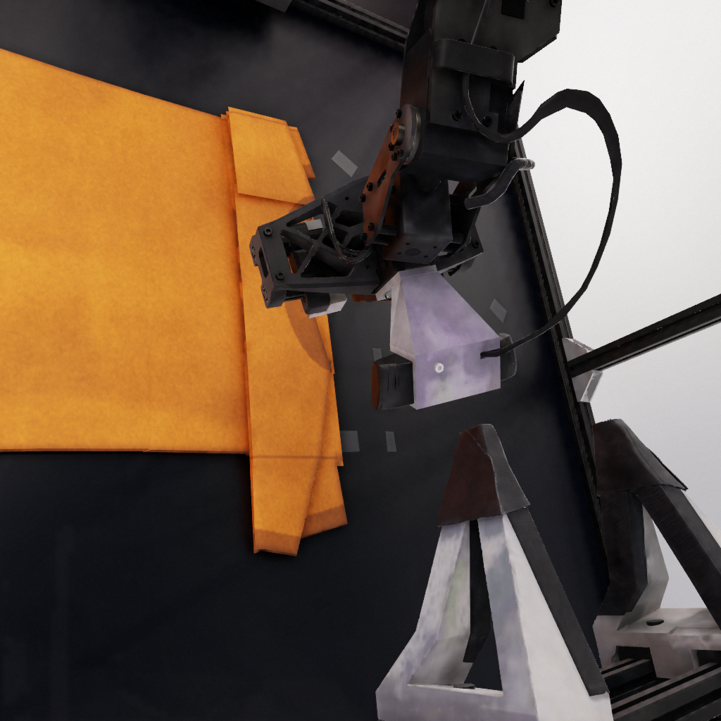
- what is distance of the surface at (471, 474) to the camera
Roughly is fine. Reply in plain English.
- The photo places the surface at (471, 474) at a depth of 19 cm.
- Which object has the greater depth, the surface at (679, 554) or the surface at (86, 401)? Reply in plain English.
- Between the surface at (679, 554) and the surface at (86, 401), the object deeper in the scene is the surface at (86, 401).
- In this picture, how far from the camera is the surface at (298, 517)? Roughly is fine. Reply in plain English.
- The camera is separated from the surface at (298, 517) by 49 cm.
- Give me the depth of the surface at (196, 371). Roughly is fine. Reply in plain English.
- From the lens, the surface at (196, 371) is about 49 cm away.
- Which is nearest the camera out of the surface at (323, 618) and the surface at (482, 281)? Reply in plain English.
- Comparing the surface at (323, 618) and the surface at (482, 281), the smaller distance from the camera belongs to the surface at (323, 618).
